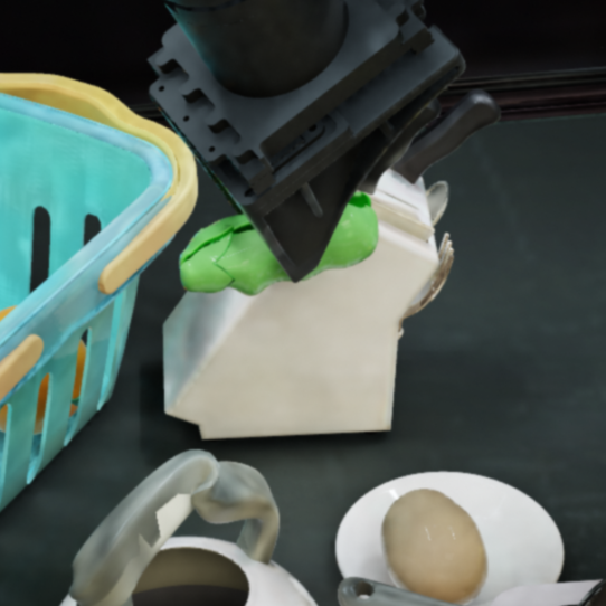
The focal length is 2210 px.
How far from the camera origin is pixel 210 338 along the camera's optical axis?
1022 millimetres

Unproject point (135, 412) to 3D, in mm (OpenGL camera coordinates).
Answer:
(-81, -53, -1071)

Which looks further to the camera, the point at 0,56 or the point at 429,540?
the point at 0,56

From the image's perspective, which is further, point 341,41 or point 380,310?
point 380,310

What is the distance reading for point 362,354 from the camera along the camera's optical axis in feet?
3.349

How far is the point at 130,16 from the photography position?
123.3cm

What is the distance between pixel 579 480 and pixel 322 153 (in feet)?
0.911

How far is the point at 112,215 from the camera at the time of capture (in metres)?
1.048

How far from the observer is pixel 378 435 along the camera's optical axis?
1.055 metres

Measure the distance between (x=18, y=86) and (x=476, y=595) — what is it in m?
0.338

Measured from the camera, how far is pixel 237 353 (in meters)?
1.016

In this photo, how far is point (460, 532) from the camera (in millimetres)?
931

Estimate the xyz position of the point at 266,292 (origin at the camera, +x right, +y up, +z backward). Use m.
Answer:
(-0.016, 0.005, -0.997)

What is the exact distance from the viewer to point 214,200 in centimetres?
121.9

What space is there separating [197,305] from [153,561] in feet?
0.531

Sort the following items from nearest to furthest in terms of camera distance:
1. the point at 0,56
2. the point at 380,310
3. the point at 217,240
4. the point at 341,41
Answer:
the point at 341,41, the point at 217,240, the point at 380,310, the point at 0,56

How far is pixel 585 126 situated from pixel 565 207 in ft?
0.279
